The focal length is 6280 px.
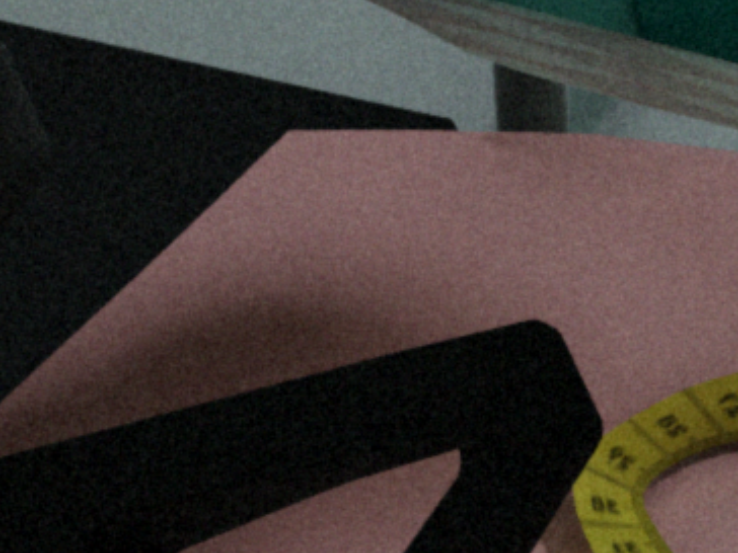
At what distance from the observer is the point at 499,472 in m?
0.638

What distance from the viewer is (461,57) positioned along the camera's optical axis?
5.413ft

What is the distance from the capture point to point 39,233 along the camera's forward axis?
117.7 cm

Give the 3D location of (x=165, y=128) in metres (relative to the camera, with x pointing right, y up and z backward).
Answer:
(-0.039, 0.028, -1.197)

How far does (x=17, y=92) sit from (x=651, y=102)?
10.7 centimetres

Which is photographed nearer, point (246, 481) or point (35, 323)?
point (246, 481)

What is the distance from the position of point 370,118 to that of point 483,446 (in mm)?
548

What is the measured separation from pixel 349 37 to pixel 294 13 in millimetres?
22

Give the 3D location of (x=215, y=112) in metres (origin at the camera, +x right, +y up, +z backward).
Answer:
(-0.029, 0.031, -1.198)

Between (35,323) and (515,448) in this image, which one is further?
(35,323)

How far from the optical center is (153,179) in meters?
1.184

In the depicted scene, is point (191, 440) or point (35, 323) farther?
point (35, 323)

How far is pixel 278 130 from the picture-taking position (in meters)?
1.189

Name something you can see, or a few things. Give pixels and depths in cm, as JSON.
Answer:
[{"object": "yellow measuring tape", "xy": [668, 426], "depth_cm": 97.9}]

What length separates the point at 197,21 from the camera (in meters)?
1.690

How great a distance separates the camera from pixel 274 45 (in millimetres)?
1673

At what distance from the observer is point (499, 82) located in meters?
1.487

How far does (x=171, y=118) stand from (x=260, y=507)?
540 millimetres
